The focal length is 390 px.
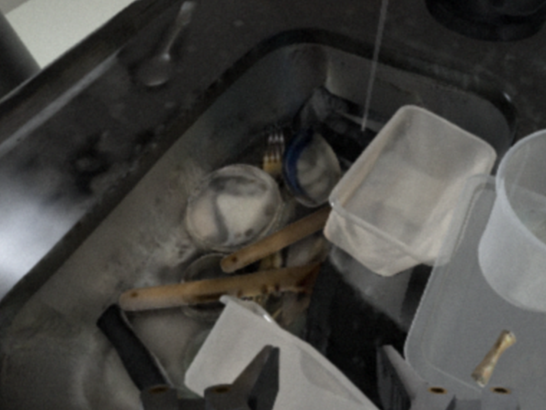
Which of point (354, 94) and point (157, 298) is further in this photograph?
point (354, 94)

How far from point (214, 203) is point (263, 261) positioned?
3.43 inches

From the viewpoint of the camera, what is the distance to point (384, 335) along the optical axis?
1.168 feet

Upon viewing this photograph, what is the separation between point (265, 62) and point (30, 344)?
357 mm

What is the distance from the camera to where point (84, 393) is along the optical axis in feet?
1.19

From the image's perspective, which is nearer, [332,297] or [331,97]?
[332,297]

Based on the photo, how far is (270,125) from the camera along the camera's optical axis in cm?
51.5

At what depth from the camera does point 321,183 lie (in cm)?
43.4

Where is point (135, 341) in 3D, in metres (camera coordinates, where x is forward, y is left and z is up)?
(0.374, 0.122, -0.123)

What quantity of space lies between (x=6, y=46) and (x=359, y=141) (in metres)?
0.44

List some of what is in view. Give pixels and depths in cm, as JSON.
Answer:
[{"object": "short tan stick", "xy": [480, 371], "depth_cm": 23.2}, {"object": "black handled knife", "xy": [108, 322], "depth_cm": 38.6}, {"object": "translucent box", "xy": [426, 167], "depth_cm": 43.2}, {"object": "wooden handled utensil", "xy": [145, 302], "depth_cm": 38.3}]

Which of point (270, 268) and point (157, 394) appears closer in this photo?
point (157, 394)

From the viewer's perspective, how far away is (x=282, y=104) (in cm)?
52.9

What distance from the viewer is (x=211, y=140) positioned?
445 millimetres

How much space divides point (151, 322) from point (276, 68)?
32.2cm

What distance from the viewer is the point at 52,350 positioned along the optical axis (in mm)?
352

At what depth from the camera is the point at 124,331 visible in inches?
14.97

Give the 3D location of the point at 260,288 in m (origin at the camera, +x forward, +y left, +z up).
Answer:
(0.387, 0.010, -0.081)
